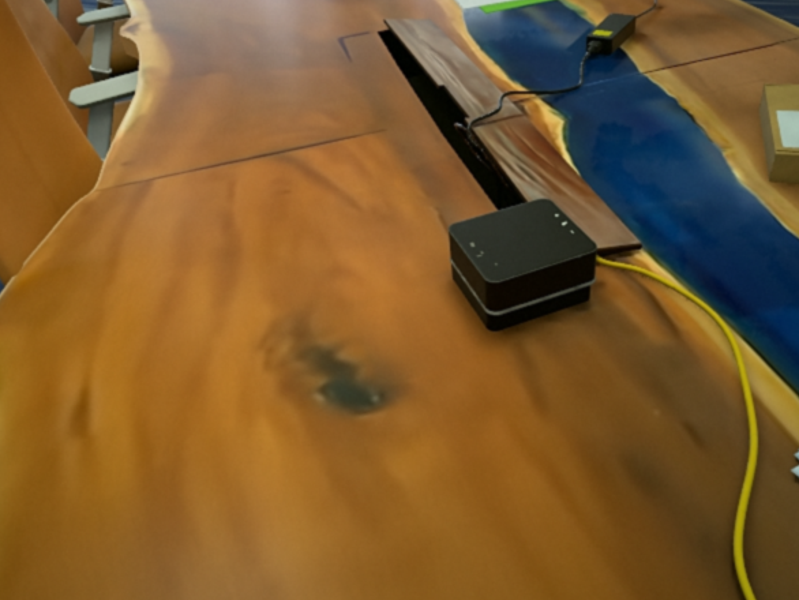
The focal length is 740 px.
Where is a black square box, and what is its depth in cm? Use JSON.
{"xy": [502, 250], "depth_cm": 78.4}
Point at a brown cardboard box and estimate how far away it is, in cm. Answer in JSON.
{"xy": [794, 135], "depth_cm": 95.2}
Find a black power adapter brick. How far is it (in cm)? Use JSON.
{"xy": [606, 38], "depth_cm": 130.8}
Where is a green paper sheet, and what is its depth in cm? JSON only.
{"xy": [526, 2], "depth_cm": 159.6}
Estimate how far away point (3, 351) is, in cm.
86.4
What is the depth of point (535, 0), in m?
1.596
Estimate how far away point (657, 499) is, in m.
0.608
